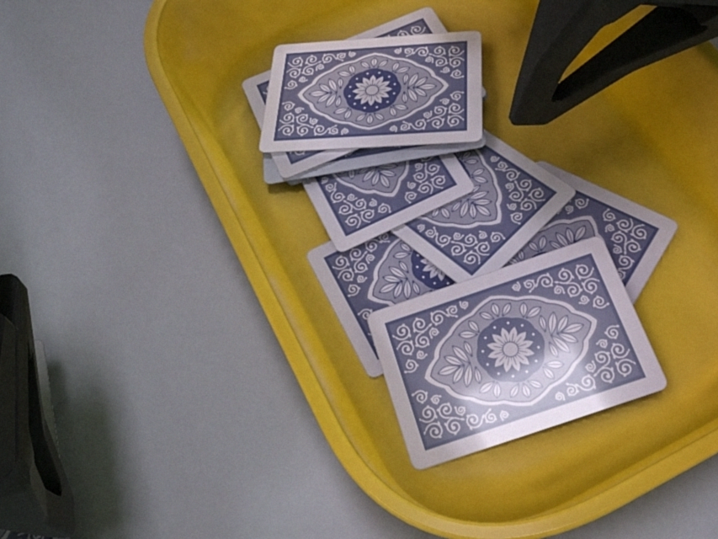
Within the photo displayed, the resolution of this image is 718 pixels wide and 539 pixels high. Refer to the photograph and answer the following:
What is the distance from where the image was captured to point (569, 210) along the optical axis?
30.4 centimetres

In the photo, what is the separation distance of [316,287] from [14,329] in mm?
119

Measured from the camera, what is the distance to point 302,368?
0.760ft

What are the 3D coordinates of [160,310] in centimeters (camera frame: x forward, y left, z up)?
(31.6, 7.5, -1.5)

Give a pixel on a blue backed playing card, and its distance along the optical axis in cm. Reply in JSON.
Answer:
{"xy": [377, 105], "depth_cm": 32.6}

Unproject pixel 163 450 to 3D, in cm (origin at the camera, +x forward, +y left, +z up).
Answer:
(29.0, 6.8, -6.3)

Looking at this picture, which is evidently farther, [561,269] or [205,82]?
[205,82]

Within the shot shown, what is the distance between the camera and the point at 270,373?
29.8 centimetres

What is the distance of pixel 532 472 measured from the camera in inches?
10.48

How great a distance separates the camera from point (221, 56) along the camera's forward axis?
34.2 cm

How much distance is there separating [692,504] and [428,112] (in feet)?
0.548

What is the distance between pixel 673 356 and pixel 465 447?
0.253 ft

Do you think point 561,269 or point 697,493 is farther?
point 561,269

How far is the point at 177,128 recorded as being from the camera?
277 mm

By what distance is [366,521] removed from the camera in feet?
0.886

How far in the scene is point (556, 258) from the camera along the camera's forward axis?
28.7 centimetres

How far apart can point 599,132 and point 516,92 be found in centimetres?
8.4

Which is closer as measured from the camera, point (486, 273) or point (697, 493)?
point (697, 493)
